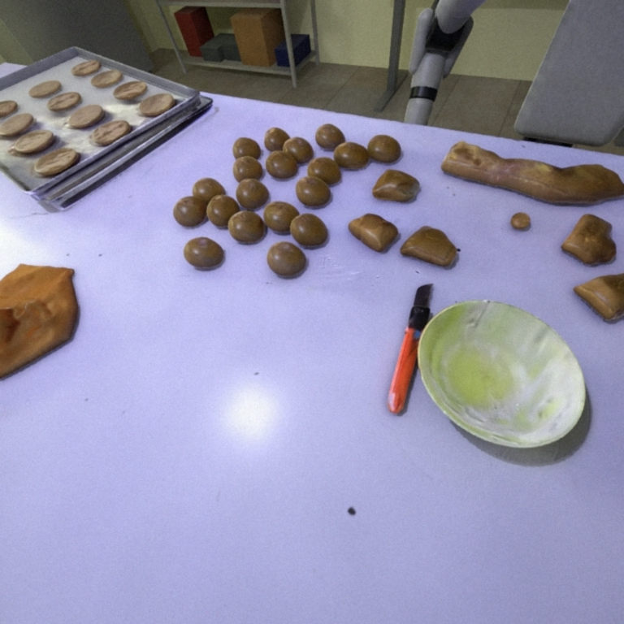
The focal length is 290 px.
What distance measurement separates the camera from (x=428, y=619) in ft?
0.857

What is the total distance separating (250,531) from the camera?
0.310m

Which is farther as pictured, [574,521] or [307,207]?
[307,207]

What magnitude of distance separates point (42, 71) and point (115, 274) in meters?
1.013

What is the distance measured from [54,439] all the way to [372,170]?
66.6cm

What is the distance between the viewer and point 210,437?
1.189 feet

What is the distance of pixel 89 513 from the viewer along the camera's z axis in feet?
1.107

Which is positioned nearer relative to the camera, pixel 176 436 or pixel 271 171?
pixel 176 436

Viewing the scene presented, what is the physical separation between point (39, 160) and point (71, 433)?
2.115 feet

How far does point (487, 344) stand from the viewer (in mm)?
364

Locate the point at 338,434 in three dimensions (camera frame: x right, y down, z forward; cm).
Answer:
(3.1, 14.4, 34.6)

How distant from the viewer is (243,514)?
318 millimetres

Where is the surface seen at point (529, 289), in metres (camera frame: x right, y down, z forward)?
(0.302, -0.031, 0.407)

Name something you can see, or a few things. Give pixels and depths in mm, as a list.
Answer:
- dough ball (286,265): 448 mm
- light green bowl (513,352): 352 mm
- brown dough portion (596,242): 401 mm
- long brown dough log (593,183): 446 mm
- flat dough round (112,127): 702 mm

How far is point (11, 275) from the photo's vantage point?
1.763 ft

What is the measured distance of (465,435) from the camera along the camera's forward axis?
0.329 metres

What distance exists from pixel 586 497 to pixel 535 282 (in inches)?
10.23

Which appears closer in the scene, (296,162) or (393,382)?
(393,382)
